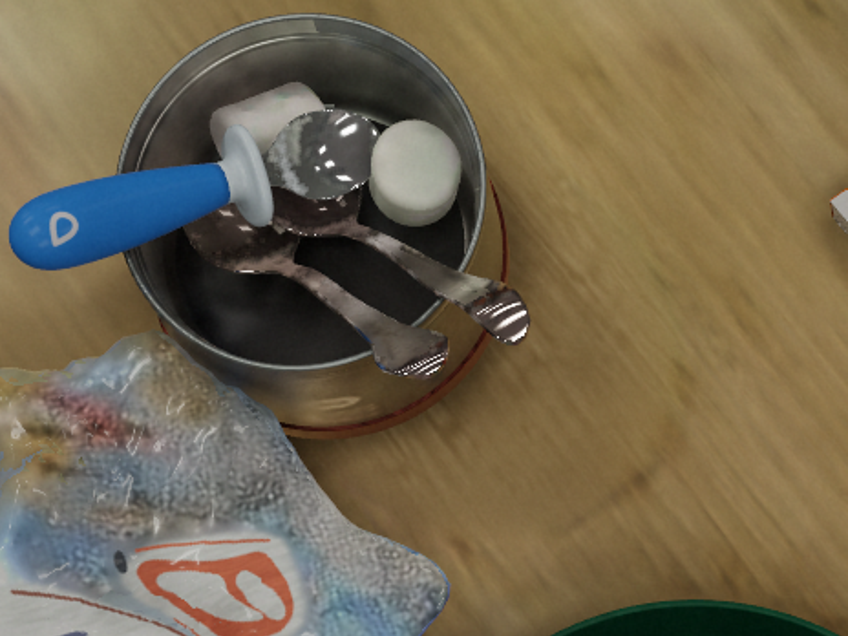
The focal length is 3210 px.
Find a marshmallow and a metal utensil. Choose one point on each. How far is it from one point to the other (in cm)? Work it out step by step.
Marshmallow: pixel (415, 165), depth ≈ 99.6 cm
Metal utensil: pixel (253, 251), depth ≈ 101.8 cm
Difference across the image ≈ 5.8 cm
Depth difference = 101.8 − 99.6 = 2.2 cm
Distance = √(difference across the image² + depth difference²) = √(5.8² + 2.2²) = 6.2 cm
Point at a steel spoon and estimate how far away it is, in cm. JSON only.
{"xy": [501, 306], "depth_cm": 92.3}
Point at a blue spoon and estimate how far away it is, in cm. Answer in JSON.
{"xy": [306, 143], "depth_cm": 100.1}
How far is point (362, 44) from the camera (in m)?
0.99
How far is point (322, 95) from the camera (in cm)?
103.7
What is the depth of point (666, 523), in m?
1.02
